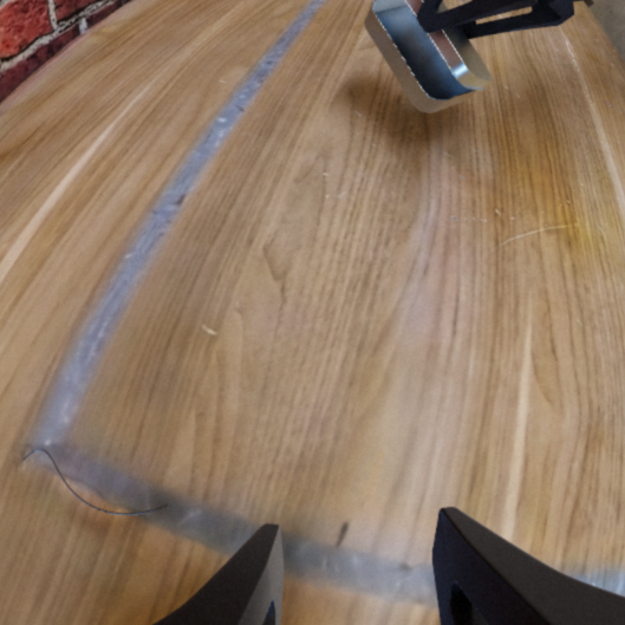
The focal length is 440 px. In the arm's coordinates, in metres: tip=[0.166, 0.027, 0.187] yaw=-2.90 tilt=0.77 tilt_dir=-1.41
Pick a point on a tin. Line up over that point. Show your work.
Tin: pixel (430, 58)
Going straight down, the gripper lands at: (322, 535)
Gap right in the image ~ 0.075 m
Gap up in the image ~ 0.306 m
Image right, in the arm's axes = (cos(yaw), sin(yaw)) = (cos(-2.90), sin(-2.90)) = (-0.971, -0.239)
Image up, in the arm's axes = (-sin(yaw), cos(yaw)) = (0.239, -0.971)
Move = gap right * image right + gap up * image up = 0.075 * (-0.971, -0.239) + 0.306 * (0.239, -0.971) = (0.000, -0.315) m
Target = tip + move = (0.166, 0.027) + (0.000, -0.315) = (0.166, -0.288) m
Length of the move = sqrt(0.000**2 + (-0.315)**2) = 0.315 m
Lined up already (within 0.02 m)? 0.315 >= 0.02, so no
